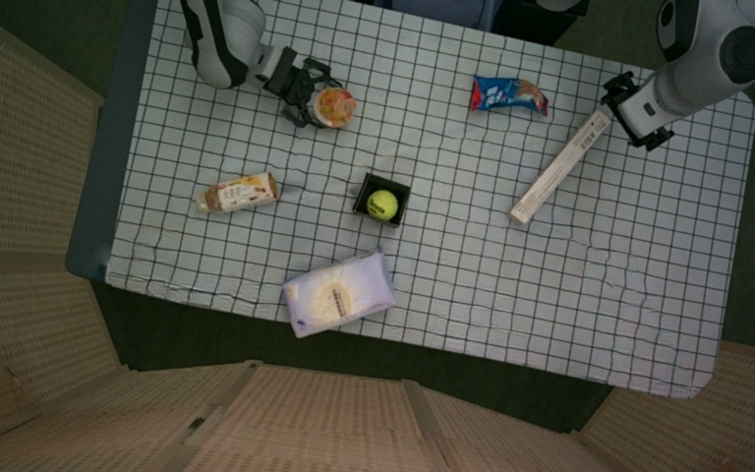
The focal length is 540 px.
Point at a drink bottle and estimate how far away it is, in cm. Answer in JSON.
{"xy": [217, 203], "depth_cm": 115.3}
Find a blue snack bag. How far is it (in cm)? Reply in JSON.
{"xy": [500, 88], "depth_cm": 120.5}
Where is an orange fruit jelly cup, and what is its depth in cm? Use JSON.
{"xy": [336, 106], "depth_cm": 118.5}
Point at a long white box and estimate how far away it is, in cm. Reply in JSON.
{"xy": [591, 127], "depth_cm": 122.5}
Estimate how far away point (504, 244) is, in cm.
124.1
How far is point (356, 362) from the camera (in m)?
1.919
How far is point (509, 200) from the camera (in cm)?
124.7
